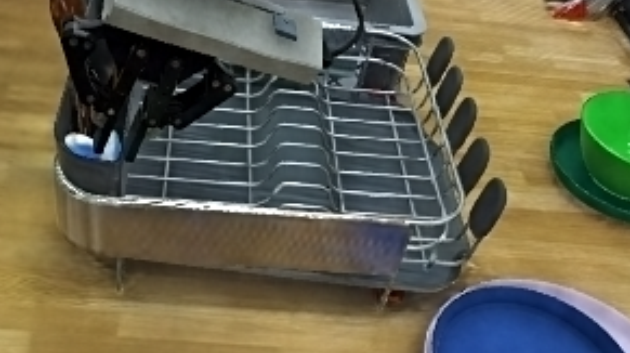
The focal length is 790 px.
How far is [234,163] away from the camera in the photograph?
2.612 ft

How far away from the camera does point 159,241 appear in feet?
2.165

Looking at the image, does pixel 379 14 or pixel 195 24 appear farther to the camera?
pixel 379 14

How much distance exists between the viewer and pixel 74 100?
0.690m

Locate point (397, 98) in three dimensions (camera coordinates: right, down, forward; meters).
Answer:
(0.102, -0.097, 1.007)

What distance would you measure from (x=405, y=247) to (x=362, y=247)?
0.127 feet

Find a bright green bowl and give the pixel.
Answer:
(620, 161)

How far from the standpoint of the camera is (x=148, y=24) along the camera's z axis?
1.451 feet

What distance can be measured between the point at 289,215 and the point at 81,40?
22.1 cm

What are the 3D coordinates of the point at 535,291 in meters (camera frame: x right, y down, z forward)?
(0.212, 0.111, 0.768)

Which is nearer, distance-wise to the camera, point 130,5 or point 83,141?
point 130,5

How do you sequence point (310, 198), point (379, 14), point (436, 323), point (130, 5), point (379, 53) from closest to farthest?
point (130, 5) < point (436, 323) < point (310, 198) < point (379, 53) < point (379, 14)

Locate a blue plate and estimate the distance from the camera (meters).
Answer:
[522, 338], 0.744 meters

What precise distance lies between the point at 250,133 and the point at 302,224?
21.2 centimetres

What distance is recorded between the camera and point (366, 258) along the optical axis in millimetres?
690

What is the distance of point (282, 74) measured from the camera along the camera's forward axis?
48.9cm

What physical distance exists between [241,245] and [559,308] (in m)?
0.319

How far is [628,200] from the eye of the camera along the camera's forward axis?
0.945 m

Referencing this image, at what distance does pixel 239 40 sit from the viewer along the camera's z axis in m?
0.465

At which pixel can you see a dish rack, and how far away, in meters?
[382, 202], 0.833 meters
